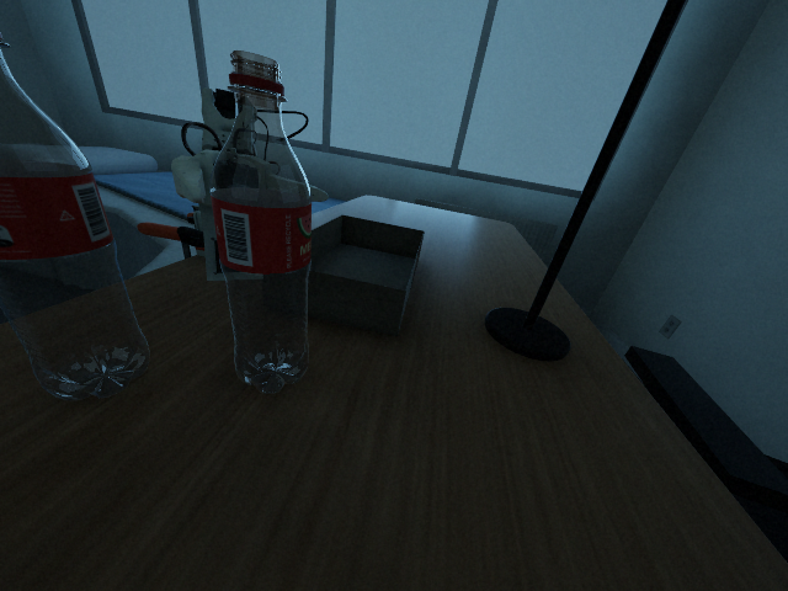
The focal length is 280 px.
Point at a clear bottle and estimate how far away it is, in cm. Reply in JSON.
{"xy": [265, 230], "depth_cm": 17.7}
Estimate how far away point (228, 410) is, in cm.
23.4
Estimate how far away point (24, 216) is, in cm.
15.3
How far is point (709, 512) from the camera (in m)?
0.221
